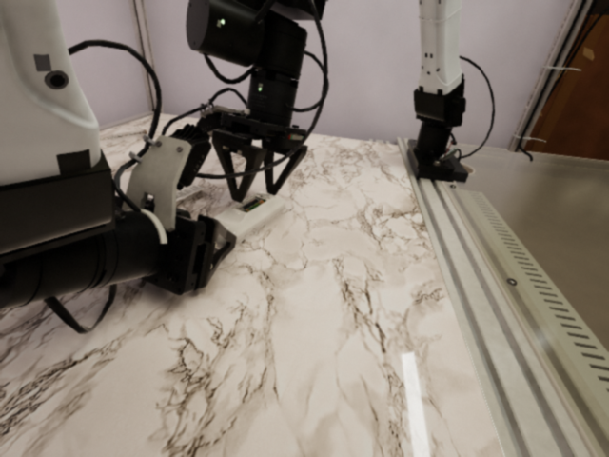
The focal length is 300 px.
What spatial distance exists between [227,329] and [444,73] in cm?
54.2

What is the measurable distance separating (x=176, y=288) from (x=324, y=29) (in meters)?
0.772

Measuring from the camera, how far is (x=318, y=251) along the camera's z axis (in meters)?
0.359

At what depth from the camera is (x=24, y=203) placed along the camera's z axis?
113mm

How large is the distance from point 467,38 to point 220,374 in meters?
0.883

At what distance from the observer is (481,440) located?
0.641 feet

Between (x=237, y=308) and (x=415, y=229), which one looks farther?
(x=415, y=229)

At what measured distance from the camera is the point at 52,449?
6.85 inches

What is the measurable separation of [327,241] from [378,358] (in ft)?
0.548

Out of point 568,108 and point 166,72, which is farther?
point 568,108

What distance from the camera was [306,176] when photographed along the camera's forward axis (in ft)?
1.836

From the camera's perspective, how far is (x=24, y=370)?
8.33 inches

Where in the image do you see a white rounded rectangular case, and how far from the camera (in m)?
(236, 224), 0.359 m

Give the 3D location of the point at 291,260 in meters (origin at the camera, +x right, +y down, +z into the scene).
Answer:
(-0.015, 0.036, 0.341)

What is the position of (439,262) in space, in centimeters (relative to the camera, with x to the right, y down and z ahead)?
(16.4, 4.1, 36.6)

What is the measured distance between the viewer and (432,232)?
42.4 cm

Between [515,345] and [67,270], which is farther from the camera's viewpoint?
[515,345]

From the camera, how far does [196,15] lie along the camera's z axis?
0.939ft
